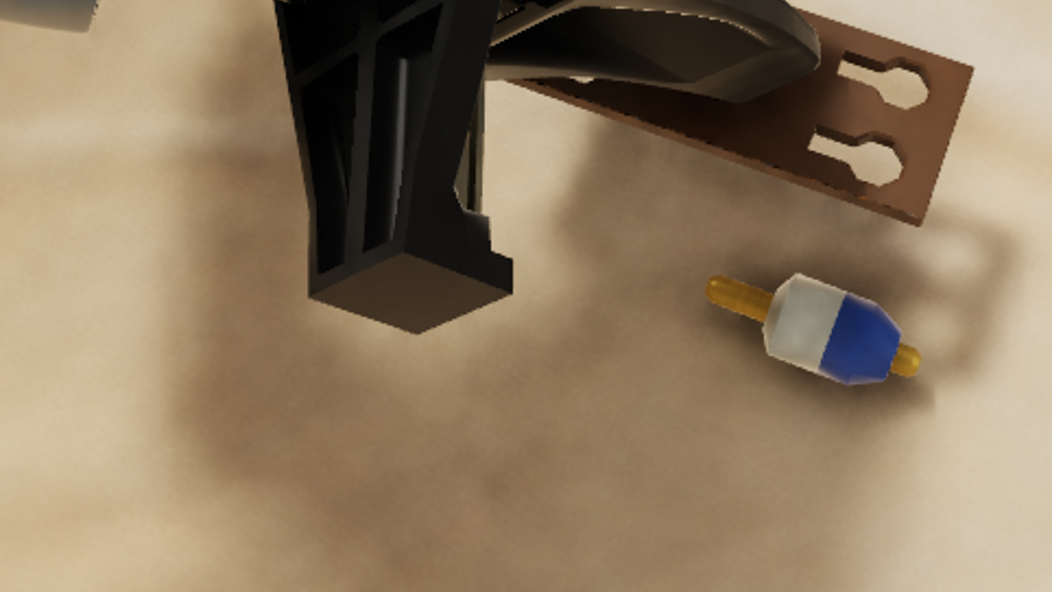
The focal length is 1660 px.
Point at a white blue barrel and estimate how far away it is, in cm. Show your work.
Position in the image: (856, 350)
Opposite edges: (707, 285), (918, 365)
Span in pixels = √((918 - 707)² + (365 - 285)²) = 226 px
Physical span ≈ 4.4 cm
Depth = focal length · physical span / span in pixels = 1660 · 4.4 / 226 = 32.3 cm
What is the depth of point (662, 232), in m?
0.351
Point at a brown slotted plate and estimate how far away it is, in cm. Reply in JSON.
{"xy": [738, 134], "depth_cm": 31.9}
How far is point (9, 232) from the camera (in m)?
0.353
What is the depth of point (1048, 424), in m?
0.329
